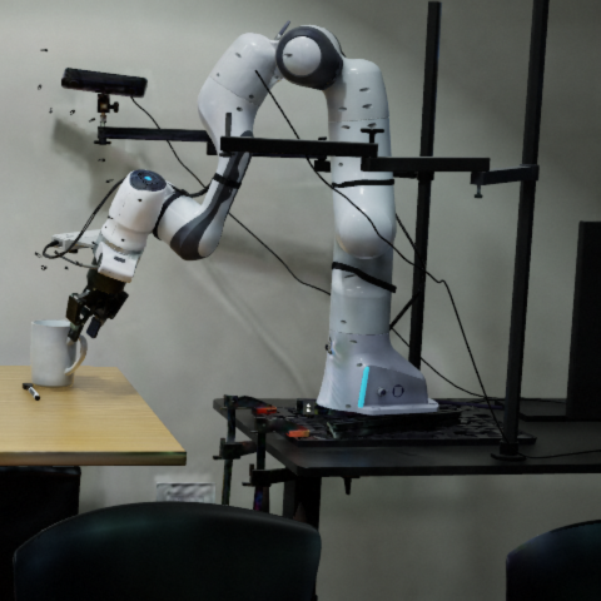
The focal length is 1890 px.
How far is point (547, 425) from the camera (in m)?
3.624
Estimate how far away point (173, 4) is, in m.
3.930
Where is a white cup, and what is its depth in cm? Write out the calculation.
Location: (45, 369)
Edge pixels: (31, 353), (86, 353)
Size in the image = 86 - 31 = 55 px
Physical size ≈ 11.0 cm
Depth = focal length * physical size / size in the image = 1890 * 11.0 / 55 = 378.0 cm
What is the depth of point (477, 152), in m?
4.082
